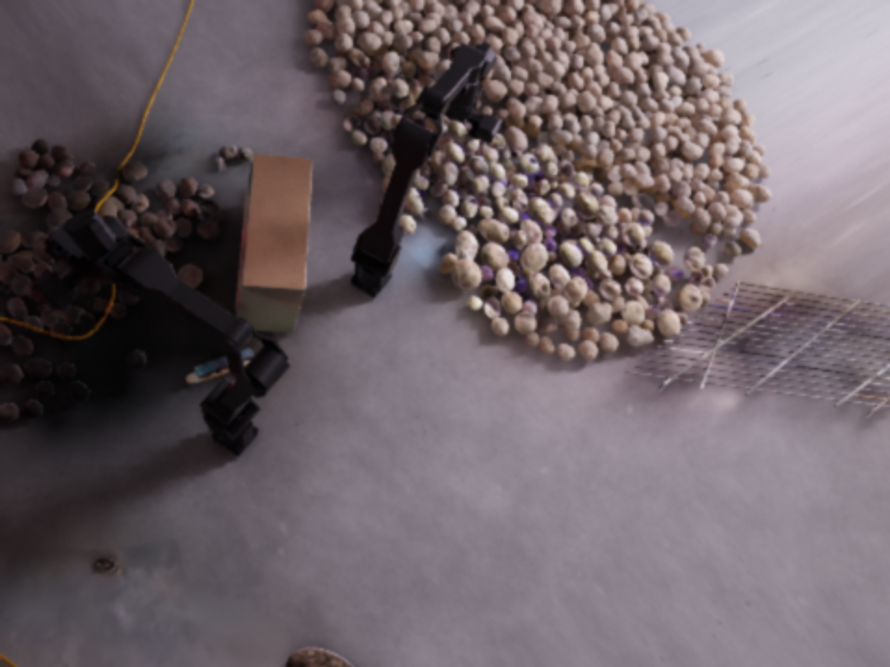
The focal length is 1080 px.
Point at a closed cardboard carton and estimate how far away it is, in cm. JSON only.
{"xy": [285, 203], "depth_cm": 221.6}
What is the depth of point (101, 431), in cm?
208.6
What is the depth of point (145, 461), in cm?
208.2
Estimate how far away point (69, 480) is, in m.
2.030
